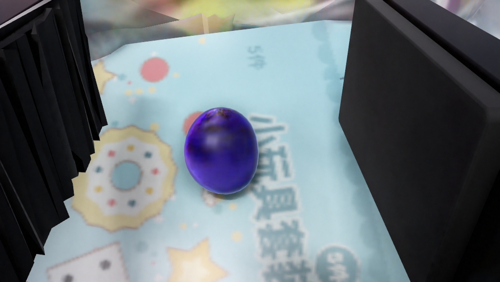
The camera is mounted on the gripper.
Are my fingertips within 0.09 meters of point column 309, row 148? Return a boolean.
True
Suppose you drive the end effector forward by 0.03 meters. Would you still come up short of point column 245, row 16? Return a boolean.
True
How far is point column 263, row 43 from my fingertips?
About 0.042 meters.
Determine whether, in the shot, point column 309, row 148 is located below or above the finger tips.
Below.
